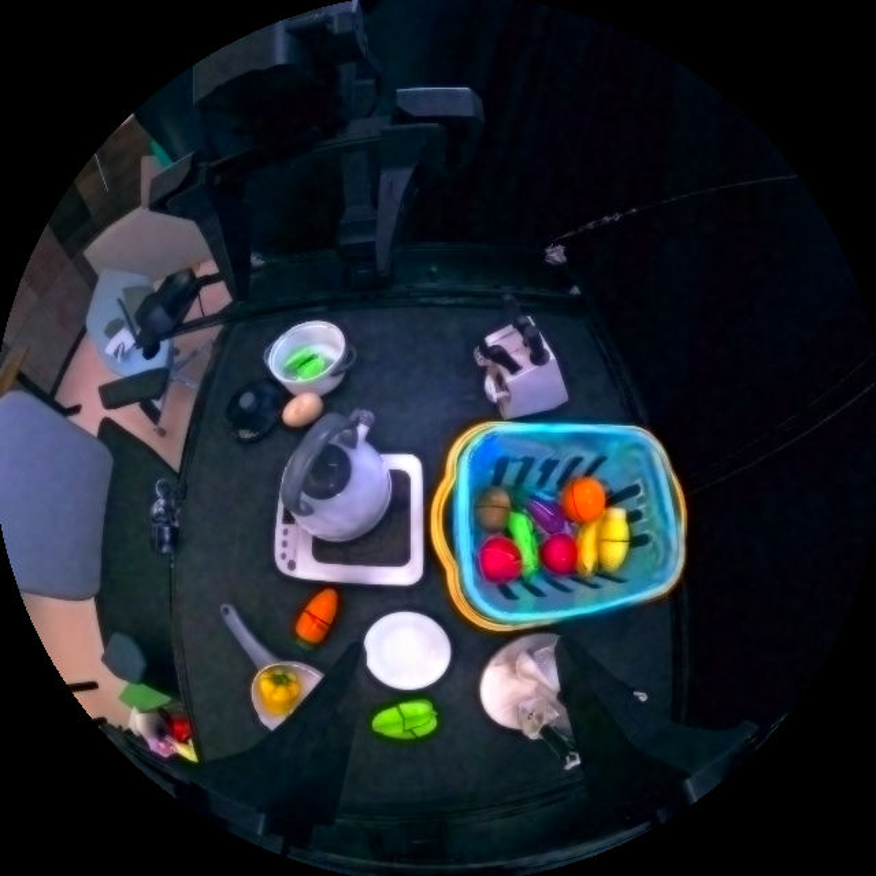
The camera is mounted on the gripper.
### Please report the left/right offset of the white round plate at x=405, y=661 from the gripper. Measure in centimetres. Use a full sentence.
The side offset from the fingertips to the white round plate at x=405, y=661 works out to 4.7 centimetres to the left.

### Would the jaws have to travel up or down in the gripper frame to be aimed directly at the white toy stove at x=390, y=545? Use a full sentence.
In the gripper's own frame, pointing straight at the white toy stove at x=390, y=545 requires the gripper to move down.

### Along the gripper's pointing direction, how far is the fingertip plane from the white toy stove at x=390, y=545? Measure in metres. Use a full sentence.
The axial distance from the jaws to the white toy stove at x=390, y=545 is 0.208 metres.

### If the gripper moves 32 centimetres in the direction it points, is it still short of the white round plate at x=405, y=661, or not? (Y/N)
N.

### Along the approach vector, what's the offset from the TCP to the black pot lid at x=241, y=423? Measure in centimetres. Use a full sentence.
Along where the gripper points, the separation between its tips and the black pot lid at x=241, y=423 is 31.8 centimetres.

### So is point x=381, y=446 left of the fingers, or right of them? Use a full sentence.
To reach point x=381, y=446, the hand has to go left.

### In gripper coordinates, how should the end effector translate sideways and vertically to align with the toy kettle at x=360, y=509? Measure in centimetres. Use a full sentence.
Aligning the claw with the toy kettle at x=360, y=509 in gripper coordinates takes 8.5 centimetres to the left and 5.2 centimetres down.

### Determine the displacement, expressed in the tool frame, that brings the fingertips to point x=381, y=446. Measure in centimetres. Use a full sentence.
In gripper coordinates, the offset from the fingertips to point x=381, y=446 is 8.5 centimetres to the left, 3.2 centimetres down and 32.1 centimetres forward.

